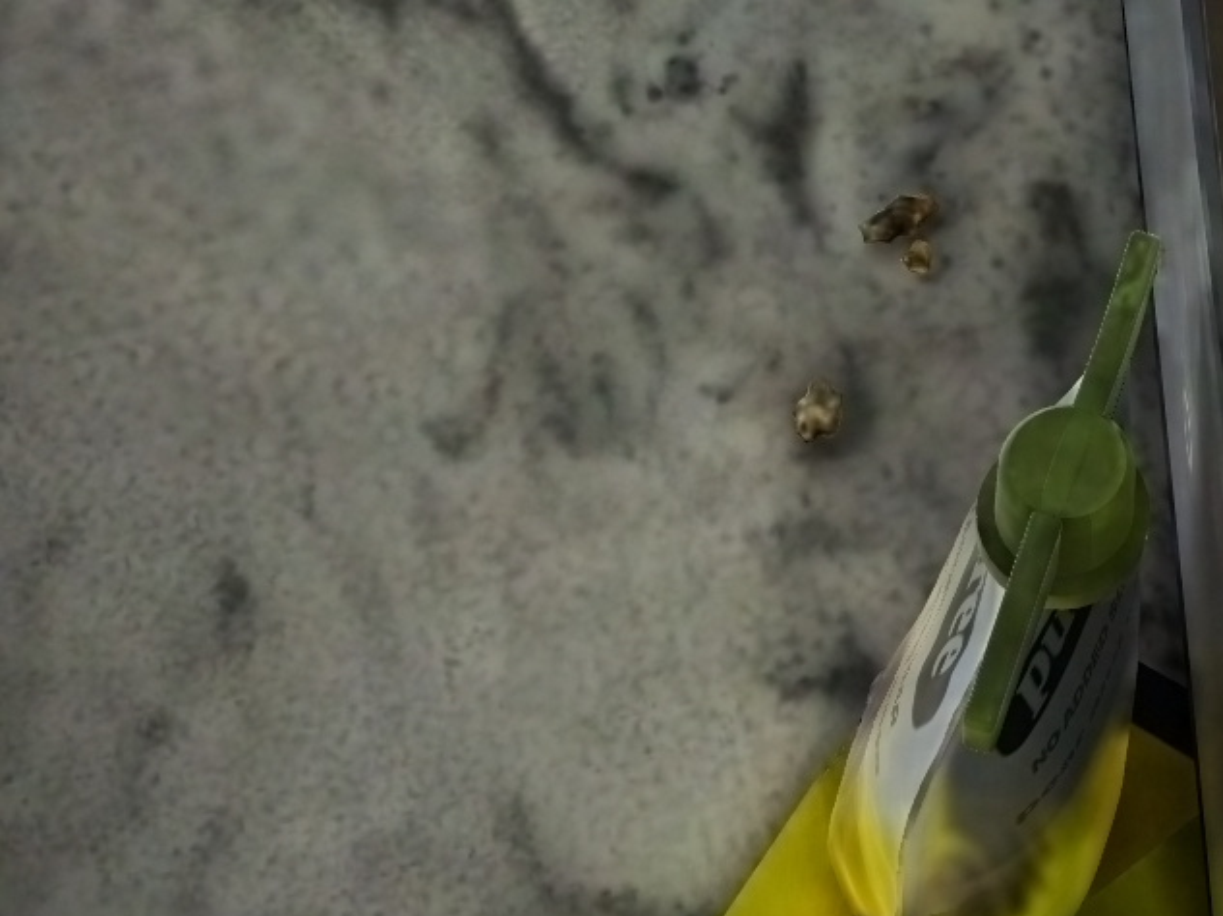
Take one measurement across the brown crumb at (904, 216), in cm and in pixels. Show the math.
Real size ≈ 1.1 cm
Endpoints: (867, 243), (931, 197)
Size in the image = √((931 − 867)² + (243 − 197)²) = 79 px
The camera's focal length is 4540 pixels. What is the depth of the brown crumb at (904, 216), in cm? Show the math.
Distance = focal length × real size ÷ size in the image = 4540 × 1.1 ÷ 79 = 63.2 cm
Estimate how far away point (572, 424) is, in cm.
63.3
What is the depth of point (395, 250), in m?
0.640
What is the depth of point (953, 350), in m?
0.638
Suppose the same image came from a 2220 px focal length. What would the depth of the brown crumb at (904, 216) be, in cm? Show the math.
Distance = focal length × real size ÷ size in the image = 2220 × 1.1 ÷ 79 = 30.9 cm
